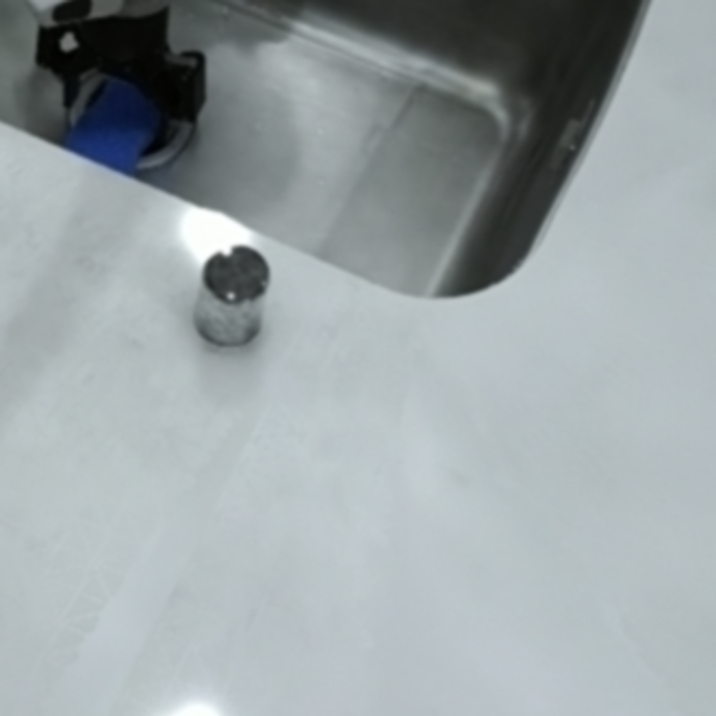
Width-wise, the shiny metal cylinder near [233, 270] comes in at 4 centimetres.
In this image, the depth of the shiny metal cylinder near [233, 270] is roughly 79 centimetres.
